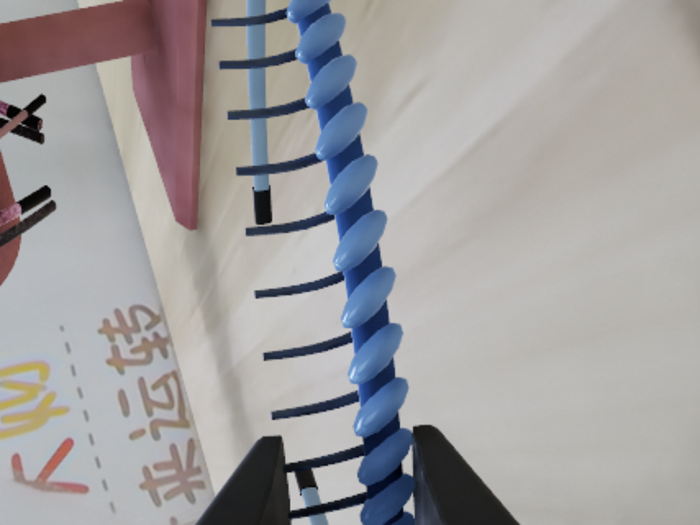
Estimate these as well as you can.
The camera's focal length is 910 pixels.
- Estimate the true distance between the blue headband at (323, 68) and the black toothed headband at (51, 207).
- About 40.1cm.
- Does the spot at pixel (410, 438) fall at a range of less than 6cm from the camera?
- No.
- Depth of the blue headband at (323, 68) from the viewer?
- About 11.4cm.
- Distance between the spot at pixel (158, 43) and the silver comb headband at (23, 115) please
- About 7.2cm.
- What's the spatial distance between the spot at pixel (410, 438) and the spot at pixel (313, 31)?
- About 5.3cm.
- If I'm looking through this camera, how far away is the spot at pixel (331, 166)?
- About 11.2cm.
